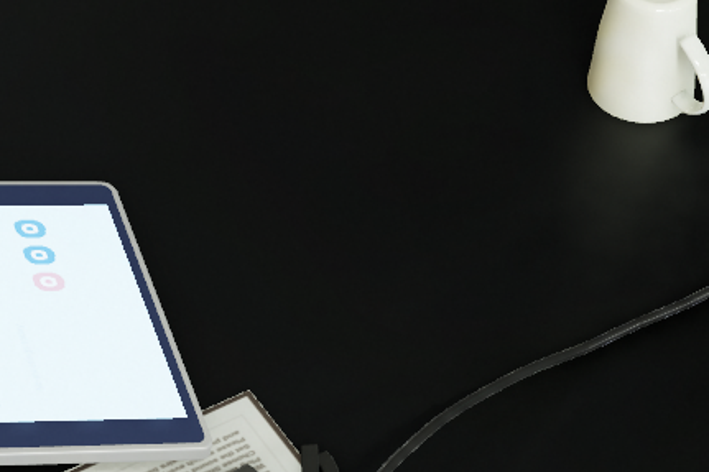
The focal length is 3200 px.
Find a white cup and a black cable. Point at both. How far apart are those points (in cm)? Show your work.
White cup: at (647, 55), depth ≈ 239.0 cm
Black cable: at (681, 303), depth ≈ 229.3 cm
Difference across the image ≈ 18.8 cm
Depth difference = 239.0 - 229.3 = 9.7 cm
Distance = sqrt(difference across the image^2 + depth difference^2) = sqrt(18.8^2 + 9.7^2) = 21.2 cm
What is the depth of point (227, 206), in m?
2.384
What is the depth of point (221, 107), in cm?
245.5
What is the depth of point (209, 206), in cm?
238.4
